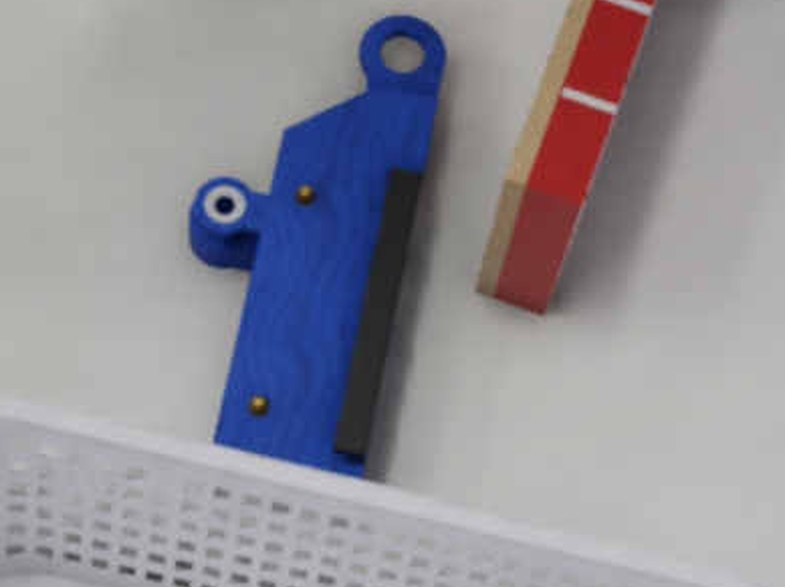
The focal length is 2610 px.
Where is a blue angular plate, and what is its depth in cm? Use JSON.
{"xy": [303, 347], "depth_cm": 100.6}
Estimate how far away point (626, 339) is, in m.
1.059
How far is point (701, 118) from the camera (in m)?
1.103
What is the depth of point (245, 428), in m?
0.990
